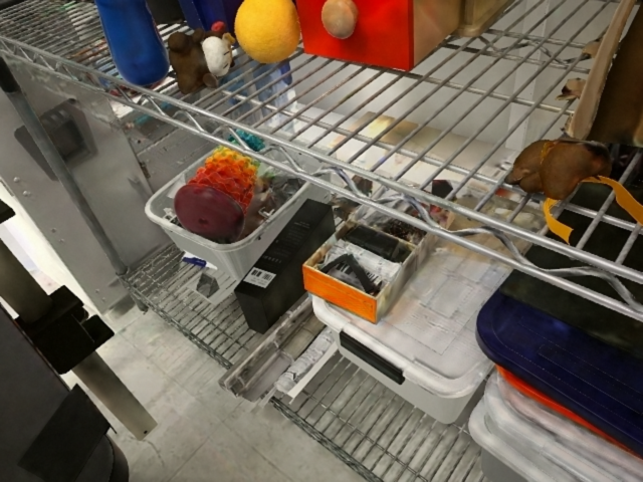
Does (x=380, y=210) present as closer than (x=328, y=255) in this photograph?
Yes

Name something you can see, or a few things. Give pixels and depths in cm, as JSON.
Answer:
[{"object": "brown toy", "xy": [581, 160], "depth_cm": 26.2}, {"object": "blue bottle", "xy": [136, 24], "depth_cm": 44.5}]

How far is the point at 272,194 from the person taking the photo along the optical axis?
112.4cm

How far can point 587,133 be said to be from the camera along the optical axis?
0.310m

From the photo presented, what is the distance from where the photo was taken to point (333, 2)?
398 millimetres

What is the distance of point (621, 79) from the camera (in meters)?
0.294

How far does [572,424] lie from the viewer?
0.588 m

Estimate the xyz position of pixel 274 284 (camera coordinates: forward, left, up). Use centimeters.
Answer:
(91.1, 8.7, -8.1)

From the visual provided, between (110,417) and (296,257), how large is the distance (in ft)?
1.775

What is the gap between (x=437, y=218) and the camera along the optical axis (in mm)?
827

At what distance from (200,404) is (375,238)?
55.9 centimetres

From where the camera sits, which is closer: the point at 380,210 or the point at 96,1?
the point at 380,210

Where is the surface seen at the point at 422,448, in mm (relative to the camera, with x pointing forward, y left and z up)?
(918, -189, -389)

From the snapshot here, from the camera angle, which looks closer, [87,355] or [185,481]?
[87,355]

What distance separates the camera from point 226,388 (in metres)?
0.849

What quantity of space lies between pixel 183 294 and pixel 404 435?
663 millimetres

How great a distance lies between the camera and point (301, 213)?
103.0 cm

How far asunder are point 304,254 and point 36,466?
814 mm
